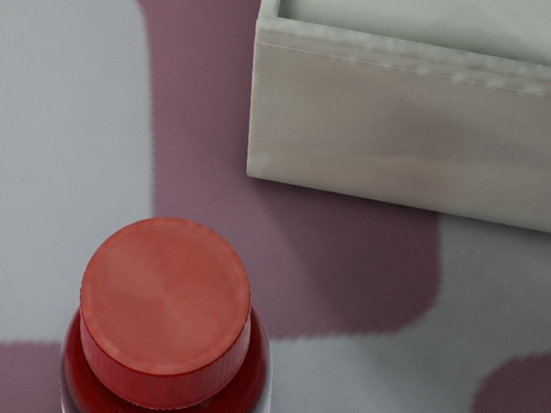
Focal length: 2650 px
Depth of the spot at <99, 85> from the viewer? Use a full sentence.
The camera sees the spot at <99, 85> at a depth of 0.613 m.
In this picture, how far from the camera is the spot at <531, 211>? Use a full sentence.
The distance between the camera and the spot at <531, 211> comes out to 0.593 m.
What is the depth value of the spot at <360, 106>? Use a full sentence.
The estimated depth of the spot at <360, 106> from the camera is 0.559 m.
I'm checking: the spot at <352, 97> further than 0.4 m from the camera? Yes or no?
Yes.
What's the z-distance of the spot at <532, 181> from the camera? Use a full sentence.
From the look of it, the spot at <532, 181> is 0.578 m from the camera.
